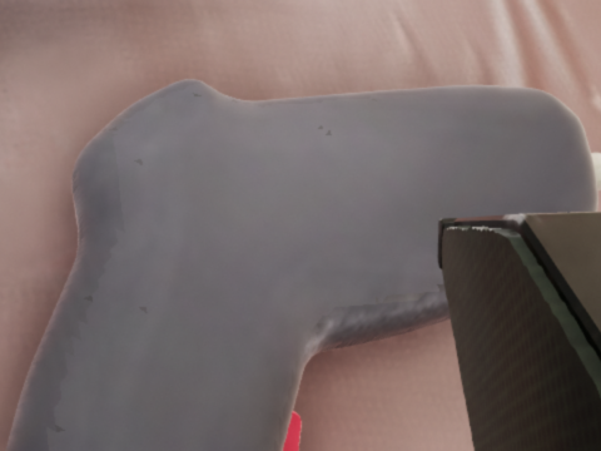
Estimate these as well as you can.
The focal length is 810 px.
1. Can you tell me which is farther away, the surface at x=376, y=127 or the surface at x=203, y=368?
The surface at x=376, y=127
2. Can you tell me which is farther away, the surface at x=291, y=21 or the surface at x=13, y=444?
The surface at x=291, y=21
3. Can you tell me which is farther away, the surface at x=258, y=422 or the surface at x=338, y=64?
The surface at x=338, y=64
